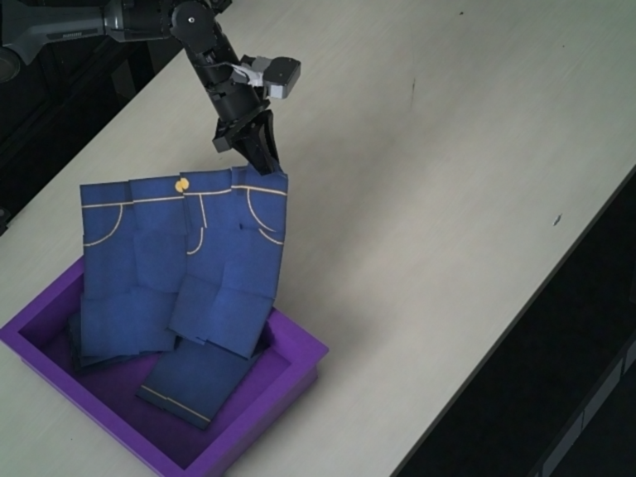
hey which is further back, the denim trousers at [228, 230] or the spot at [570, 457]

spot at [570, 457]

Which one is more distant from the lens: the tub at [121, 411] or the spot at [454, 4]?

spot at [454, 4]

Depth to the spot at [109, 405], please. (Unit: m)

2.22

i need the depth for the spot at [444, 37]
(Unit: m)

2.55

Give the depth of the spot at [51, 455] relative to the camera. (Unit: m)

2.19

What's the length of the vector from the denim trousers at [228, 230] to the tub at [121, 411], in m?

0.29

